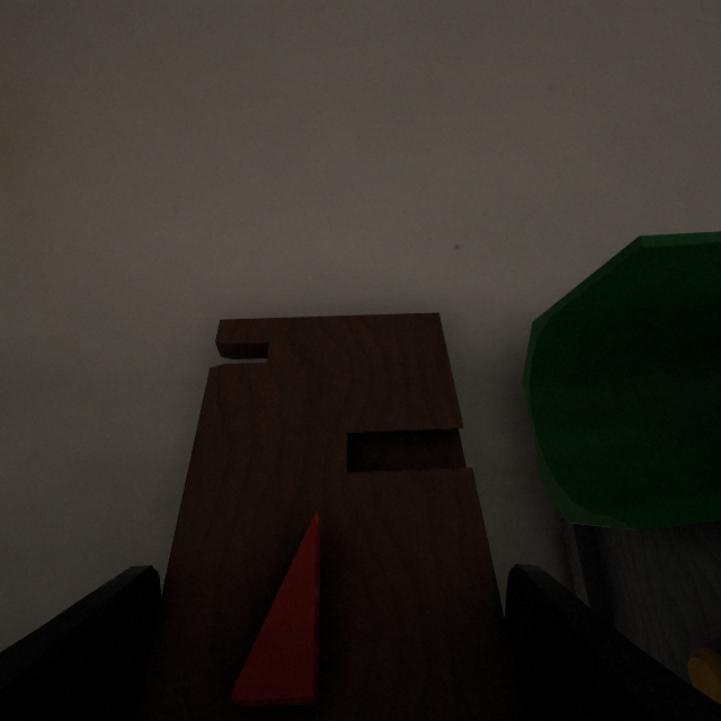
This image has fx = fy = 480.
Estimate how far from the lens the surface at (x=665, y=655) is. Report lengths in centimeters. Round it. about 14 cm
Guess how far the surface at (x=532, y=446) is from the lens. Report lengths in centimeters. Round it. about 19 cm
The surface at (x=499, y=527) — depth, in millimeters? about 181 mm
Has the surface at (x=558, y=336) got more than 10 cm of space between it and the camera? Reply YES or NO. YES
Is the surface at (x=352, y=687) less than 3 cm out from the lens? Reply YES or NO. NO
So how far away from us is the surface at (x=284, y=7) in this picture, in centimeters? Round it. about 24 cm
